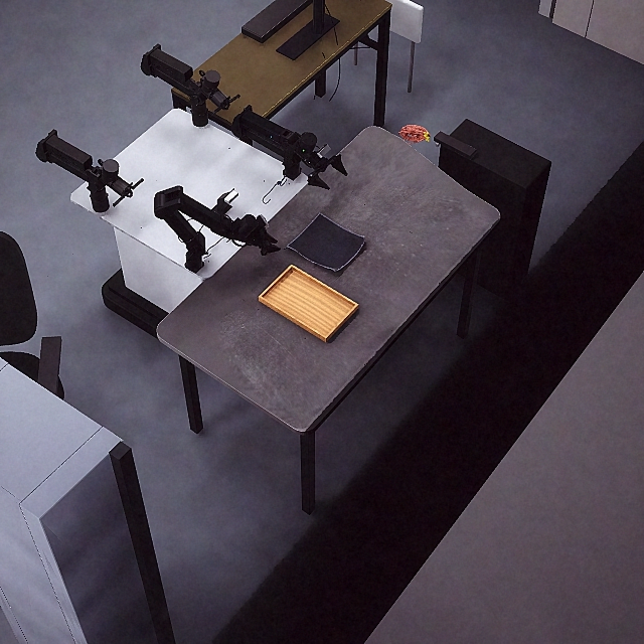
How far would I have to move to get from the point at <281, 637> to the wooden tray @ <315, 312> in a straight line? Reply in plain English.
=> Approximately 4ft.
how about the point at <373, 148>, is it farther than 26ft from the camera
True or false?
=> false
How far from the camera would you say the dark grey cloth @ <330, 238> is? Reply in plain English.
=> The dark grey cloth @ <330, 238> sits about 15ft away.
depth check: the wooden tray @ <315, 312> beyond the screen @ <308, 36>? True or false?
=> false
Q: distance between the screen @ <308, 36> and the dark grey cloth @ <330, 238>? Reply in plain English.
=> Roughly 4ft in a straight line.
Relative to the camera, is the point at <58, 220> nearer than the point at <281, 637>? True or false?
=> false
